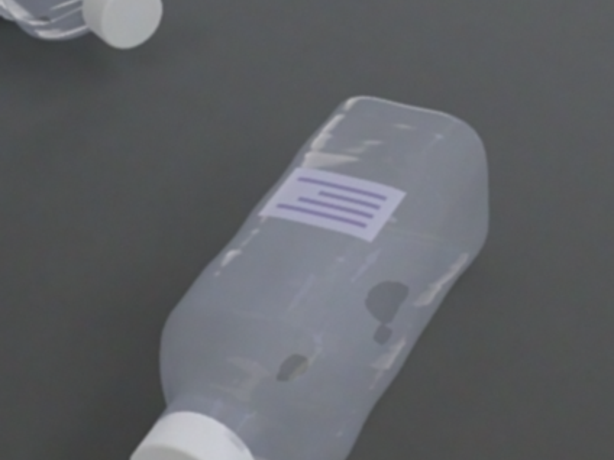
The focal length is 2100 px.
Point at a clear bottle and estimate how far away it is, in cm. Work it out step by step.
Location: (352, 310)
Edges: (214, 257), (396, 374)
Size in the image = sqrt((396 - 214)**2 + (374 - 257)**2) = 216 px
Actual size ~ 8.0 cm
Distance = focal length * actual size / size in the image = 2100 * 8.0 / 216 = 77.8 cm
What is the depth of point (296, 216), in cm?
76.3
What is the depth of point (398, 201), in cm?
77.2
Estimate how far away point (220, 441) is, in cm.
69.2
